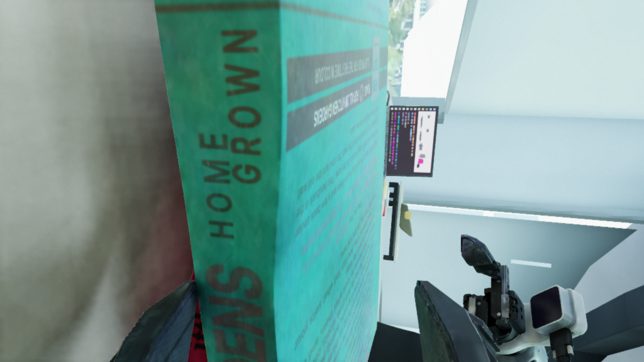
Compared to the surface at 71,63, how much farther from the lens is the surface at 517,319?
12 inches
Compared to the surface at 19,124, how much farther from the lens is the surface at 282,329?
1 inch
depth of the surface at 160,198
5 inches
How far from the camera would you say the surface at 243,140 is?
4 inches
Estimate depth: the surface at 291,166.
4 inches
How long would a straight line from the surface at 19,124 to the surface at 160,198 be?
2 inches
